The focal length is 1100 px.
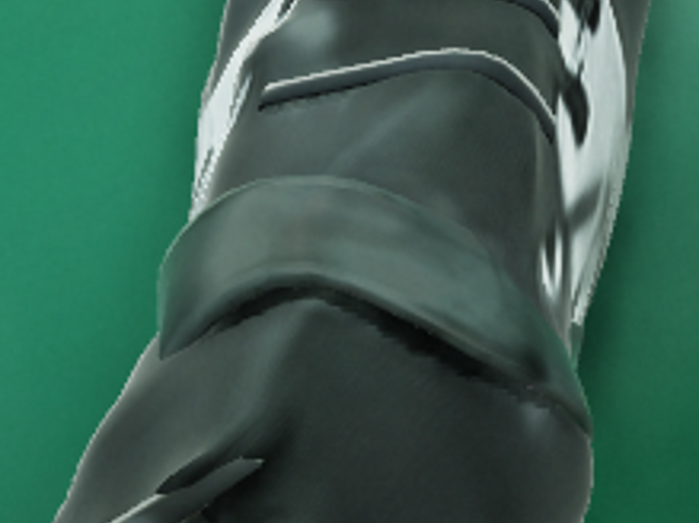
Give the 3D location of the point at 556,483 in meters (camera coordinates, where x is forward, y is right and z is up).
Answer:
(0.135, 0.026, -0.027)

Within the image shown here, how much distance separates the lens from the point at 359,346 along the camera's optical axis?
0.410 ft

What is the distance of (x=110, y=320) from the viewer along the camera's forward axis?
23.2 cm

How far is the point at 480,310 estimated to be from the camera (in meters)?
0.13

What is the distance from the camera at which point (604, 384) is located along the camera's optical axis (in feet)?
0.68

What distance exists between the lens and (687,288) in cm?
20.6

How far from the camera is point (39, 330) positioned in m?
0.23

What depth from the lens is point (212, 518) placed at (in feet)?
0.33

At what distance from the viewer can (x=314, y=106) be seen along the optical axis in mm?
152

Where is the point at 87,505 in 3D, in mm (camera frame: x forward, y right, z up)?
(120, -29, -27)

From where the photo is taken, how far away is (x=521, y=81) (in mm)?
143

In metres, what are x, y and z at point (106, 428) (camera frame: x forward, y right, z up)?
(0.127, -0.028, -0.019)
